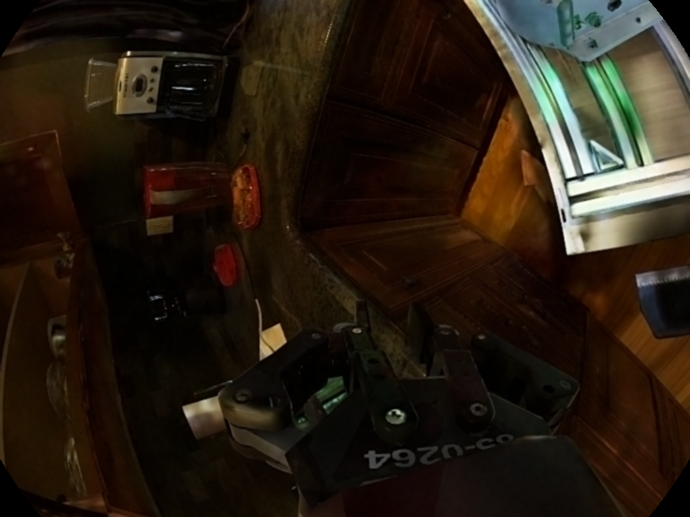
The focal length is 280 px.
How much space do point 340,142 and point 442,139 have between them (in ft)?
1.247

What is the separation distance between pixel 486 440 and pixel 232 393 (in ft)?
0.256

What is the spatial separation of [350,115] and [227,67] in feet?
1.369

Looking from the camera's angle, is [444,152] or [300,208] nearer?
[300,208]

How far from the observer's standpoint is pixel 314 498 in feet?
0.143

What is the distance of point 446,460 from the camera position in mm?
33

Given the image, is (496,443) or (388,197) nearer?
(496,443)

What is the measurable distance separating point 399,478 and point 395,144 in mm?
682

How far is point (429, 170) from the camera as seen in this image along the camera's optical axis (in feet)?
2.570

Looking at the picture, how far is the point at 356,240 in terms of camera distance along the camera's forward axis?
0.632m

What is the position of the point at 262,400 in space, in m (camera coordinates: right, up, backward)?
(-0.025, -0.044, -0.074)

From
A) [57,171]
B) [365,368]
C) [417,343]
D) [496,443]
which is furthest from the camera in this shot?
[57,171]

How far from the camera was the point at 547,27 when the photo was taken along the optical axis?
14.9 cm

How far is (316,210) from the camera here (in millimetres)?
596

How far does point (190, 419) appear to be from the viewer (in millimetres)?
468

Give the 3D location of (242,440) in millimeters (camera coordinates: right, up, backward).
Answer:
(-34, -59, -72)

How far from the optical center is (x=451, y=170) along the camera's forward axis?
86.9 centimetres
